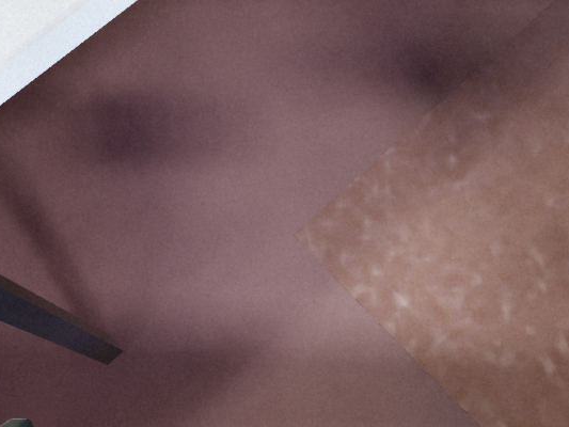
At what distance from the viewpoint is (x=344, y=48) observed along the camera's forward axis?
3.875ft

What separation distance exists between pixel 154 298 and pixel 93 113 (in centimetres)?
33.4

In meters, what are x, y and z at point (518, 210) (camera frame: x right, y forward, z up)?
(0.356, 1.069, 0.004)

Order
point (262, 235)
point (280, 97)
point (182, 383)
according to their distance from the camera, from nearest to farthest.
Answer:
point (182, 383) < point (262, 235) < point (280, 97)

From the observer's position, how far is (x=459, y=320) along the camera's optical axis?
40.16 inches

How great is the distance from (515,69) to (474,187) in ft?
0.72

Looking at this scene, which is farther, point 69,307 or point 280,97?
point 280,97

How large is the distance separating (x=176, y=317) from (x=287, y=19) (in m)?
0.54

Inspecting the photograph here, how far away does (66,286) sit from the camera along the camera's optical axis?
1.07 m

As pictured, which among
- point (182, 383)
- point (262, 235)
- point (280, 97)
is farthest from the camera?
point (280, 97)

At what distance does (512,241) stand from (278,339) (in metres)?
0.38

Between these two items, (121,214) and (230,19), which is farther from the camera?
(230,19)

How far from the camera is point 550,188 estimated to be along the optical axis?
3.535 ft

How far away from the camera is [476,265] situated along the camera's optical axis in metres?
1.04

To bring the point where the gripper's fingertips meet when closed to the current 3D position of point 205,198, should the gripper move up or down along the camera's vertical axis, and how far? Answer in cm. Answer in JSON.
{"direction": "up", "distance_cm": 6.1}

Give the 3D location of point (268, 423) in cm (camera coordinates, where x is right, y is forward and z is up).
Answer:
(-2.2, 99.2, -29.5)

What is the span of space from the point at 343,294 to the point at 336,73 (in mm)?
373

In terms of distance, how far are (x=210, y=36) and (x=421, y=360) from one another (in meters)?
0.64

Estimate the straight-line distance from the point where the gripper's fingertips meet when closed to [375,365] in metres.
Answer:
0.93

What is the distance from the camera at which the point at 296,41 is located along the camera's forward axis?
1191 mm

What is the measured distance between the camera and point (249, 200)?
1.10 metres

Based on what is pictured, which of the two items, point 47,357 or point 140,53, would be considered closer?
point 47,357

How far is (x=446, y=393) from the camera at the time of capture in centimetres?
99.0

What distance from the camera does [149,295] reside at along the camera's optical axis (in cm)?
106.2

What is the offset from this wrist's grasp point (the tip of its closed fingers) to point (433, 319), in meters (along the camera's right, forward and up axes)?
(0.207, 0.914, -0.118)

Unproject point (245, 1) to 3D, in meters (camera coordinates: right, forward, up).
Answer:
(-0.068, 1.223, 0.367)

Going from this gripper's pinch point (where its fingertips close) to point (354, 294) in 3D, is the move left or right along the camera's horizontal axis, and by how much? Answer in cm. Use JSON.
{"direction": "right", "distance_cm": 9.4}
